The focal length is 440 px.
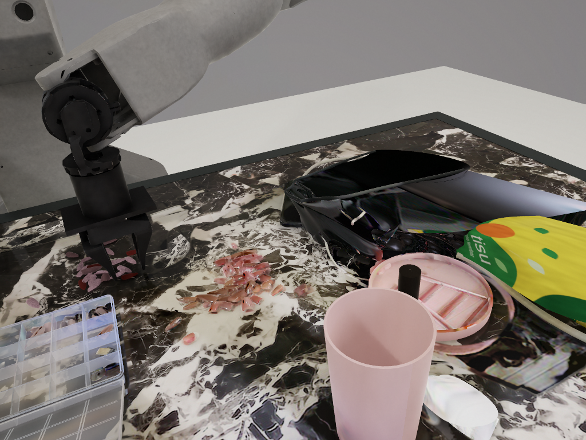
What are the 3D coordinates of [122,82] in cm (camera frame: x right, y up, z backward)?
(-18.2, 14.6, -47.2)

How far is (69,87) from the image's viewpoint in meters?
0.438

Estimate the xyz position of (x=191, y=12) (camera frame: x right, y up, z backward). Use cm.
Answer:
(-11.8, 24.1, -51.6)

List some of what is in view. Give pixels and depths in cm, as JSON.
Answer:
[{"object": "black bag", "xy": [394, 197], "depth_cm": 57.4}, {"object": "pink cup", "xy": [362, 357], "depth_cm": 38.8}, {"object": "white rounded block", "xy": [449, 395], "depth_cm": 38.8}]

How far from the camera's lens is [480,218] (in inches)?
22.04

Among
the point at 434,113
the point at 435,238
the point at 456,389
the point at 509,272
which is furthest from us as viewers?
the point at 434,113

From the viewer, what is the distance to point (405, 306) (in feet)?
1.146

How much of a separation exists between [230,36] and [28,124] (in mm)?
469

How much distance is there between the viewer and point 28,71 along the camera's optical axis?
0.749 metres

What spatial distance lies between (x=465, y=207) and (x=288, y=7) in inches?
15.33

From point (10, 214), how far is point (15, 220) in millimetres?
27

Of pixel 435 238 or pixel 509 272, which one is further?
pixel 435 238

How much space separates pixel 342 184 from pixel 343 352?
0.346m

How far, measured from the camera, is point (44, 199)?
0.867m

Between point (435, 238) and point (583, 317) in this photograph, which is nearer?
point (583, 317)

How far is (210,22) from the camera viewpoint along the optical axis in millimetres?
529

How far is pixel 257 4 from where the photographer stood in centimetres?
56.9

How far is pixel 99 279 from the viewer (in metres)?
0.588
